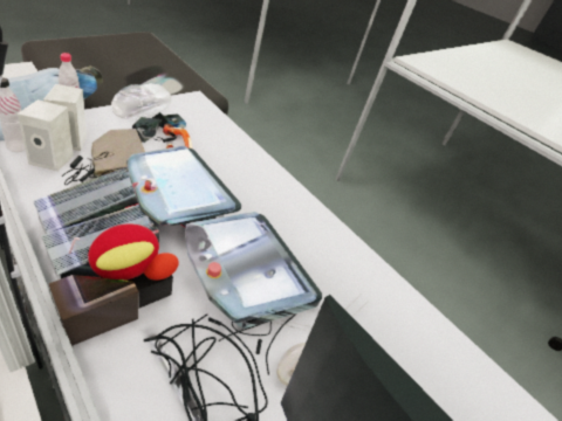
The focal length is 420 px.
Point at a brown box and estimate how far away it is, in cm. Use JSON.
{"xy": [86, 310], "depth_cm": 79.2}
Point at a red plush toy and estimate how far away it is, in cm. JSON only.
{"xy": [134, 257], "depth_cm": 82.2}
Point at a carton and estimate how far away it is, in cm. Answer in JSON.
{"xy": [39, 119], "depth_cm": 112.0}
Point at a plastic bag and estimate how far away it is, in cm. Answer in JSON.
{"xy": [136, 102], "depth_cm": 156.5}
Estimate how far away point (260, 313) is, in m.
0.889
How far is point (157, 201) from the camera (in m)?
1.032
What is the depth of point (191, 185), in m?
1.092
